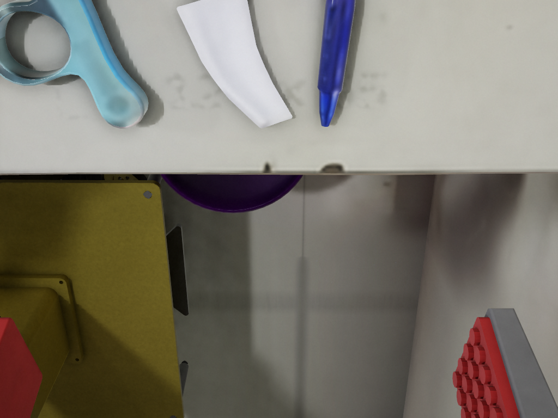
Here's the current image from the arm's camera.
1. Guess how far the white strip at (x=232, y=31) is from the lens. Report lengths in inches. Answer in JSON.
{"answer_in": 10.3}
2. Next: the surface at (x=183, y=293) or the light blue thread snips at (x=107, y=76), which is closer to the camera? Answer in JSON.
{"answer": "light blue thread snips at (x=107, y=76)"}
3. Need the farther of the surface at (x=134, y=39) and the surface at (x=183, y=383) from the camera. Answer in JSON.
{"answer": "surface at (x=183, y=383)"}
